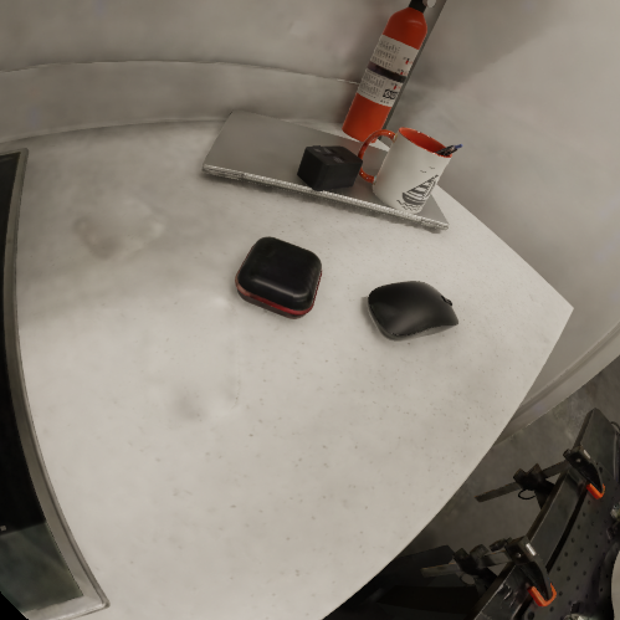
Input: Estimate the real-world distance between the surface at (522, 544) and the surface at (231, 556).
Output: It comes to 0.299 m.
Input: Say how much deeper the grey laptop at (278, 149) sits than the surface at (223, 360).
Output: Depth difference is 0.203 m.
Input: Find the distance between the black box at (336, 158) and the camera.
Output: It's about 0.399 m away.
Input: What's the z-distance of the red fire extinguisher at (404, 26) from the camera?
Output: About 0.450 m from the camera.
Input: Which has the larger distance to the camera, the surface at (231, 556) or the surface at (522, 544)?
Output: The surface at (522, 544) sits farther back.
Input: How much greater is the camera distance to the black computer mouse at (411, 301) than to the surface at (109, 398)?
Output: About 0.105 m.
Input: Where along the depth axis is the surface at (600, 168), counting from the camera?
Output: Estimated at 0.396 m.
